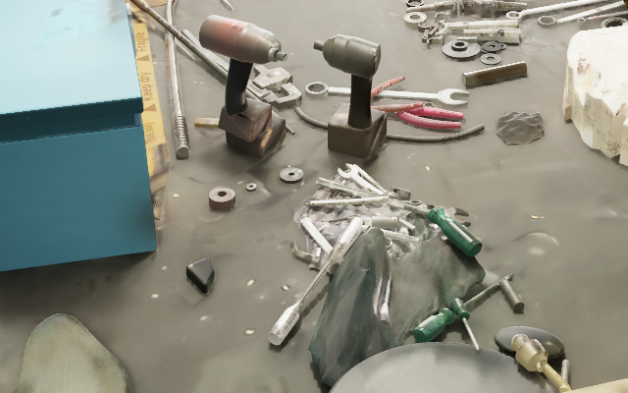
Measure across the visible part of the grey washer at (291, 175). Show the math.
Real size ≈ 4.9 cm
Edges: (279, 175), (303, 175)
Apparent size = 303 - 279 = 24 px
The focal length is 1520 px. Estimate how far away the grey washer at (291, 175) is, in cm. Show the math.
Distance = focal length * real size / apparent size = 1520 * 4.9 / 24 = 310.3 cm
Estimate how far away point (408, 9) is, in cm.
361.4
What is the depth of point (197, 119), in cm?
324.7
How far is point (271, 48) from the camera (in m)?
2.981
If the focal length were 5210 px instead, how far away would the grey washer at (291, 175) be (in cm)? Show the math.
Distance = focal length * real size / apparent size = 5210 * 4.9 / 24 = 1063.7 cm
